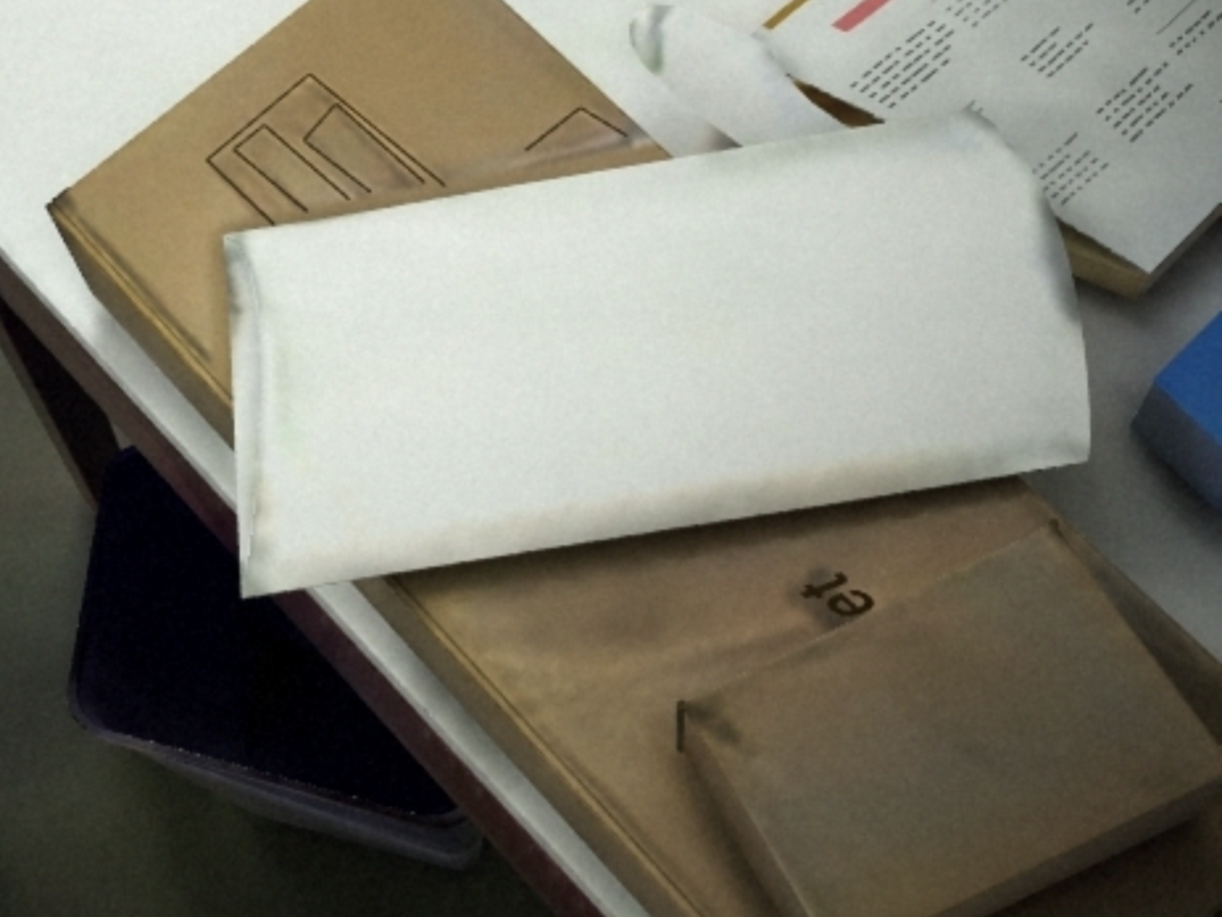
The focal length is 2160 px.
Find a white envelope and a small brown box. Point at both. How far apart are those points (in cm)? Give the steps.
White envelope: at (396, 449), depth ~ 72.5 cm
Small brown box: at (920, 776), depth ~ 63.1 cm
Difference across the image ~ 17.7 cm
Depth difference = 72.5 - 63.1 = 9.4 cm
Total distance = sqrt(difference across the image**2 + depth difference**2) = sqrt(17.7**2 + 9.4**2) = 20.0 cm
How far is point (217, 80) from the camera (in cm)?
81.7
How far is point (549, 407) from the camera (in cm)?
72.7
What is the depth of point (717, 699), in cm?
64.7
